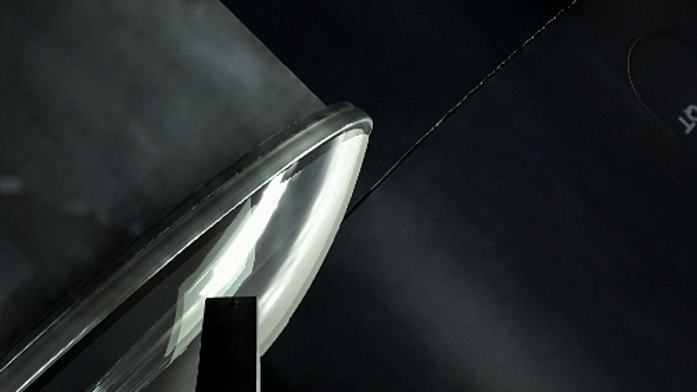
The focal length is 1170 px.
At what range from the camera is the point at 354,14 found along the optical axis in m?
0.398

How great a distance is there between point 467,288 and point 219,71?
19.5 centimetres

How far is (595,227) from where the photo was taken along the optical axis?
398 millimetres

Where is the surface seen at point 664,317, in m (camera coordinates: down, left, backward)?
(0.041, -0.106, -0.397)

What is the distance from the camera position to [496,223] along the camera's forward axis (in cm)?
39.5

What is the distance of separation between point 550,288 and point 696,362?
5.5 centimetres

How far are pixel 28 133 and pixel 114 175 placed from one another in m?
0.016

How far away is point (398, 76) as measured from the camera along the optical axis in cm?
39.7

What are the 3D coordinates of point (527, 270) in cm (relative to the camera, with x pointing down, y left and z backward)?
(2.5, -6.0, -39.5)

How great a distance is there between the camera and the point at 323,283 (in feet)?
1.370

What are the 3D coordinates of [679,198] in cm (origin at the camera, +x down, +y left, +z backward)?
(0.1, -11.5, -41.2)

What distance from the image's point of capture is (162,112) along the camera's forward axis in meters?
0.205

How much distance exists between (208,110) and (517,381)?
0.222 metres

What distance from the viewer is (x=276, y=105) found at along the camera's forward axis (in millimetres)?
228

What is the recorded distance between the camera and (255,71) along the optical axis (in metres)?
0.233

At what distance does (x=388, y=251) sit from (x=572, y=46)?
0.101m

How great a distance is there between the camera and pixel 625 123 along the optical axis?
417 mm

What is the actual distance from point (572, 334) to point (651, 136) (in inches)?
3.11
